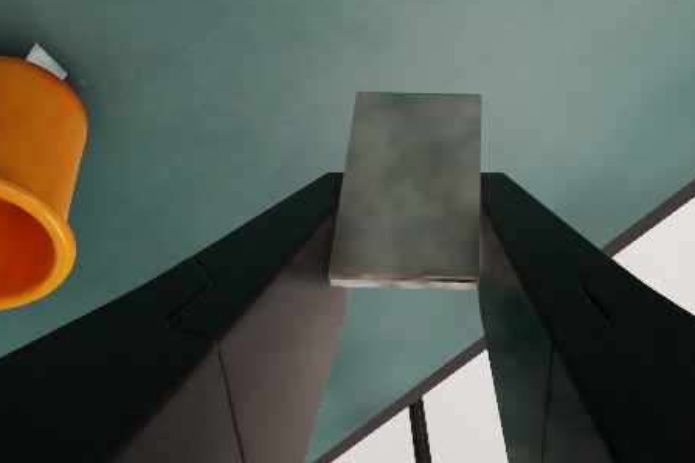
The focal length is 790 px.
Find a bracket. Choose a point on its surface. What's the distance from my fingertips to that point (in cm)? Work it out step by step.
Where the fingertips would meet: pixel (426, 192), depth ≈ 12.1 cm
Bracket: pixel (438, 153), depth ≈ 10.9 cm
Forward = object depth - fingertip depth = 10.9 - 12.1 = -1.2 cm
Right of the fingertips ≈ 0.2 cm
Down from the fingertips ≈ -0.6 cm
Total distance = √(forward² + right² + down²) = √((-1.2)² + 0.2² + (-0.6)²) = 1.4 cm
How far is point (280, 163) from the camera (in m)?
0.304
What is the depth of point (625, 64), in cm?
29.9
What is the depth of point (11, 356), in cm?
6.3
